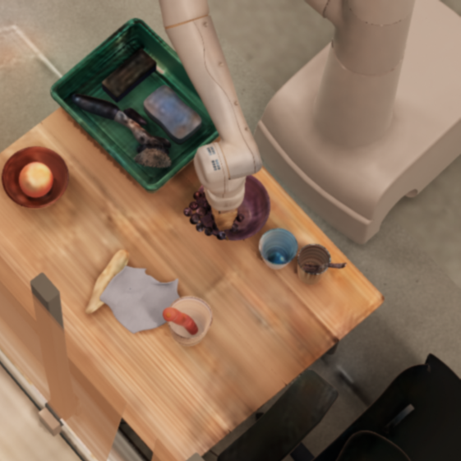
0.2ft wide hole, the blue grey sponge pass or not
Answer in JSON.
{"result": false}
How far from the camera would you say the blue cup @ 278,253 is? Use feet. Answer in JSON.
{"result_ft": 13}
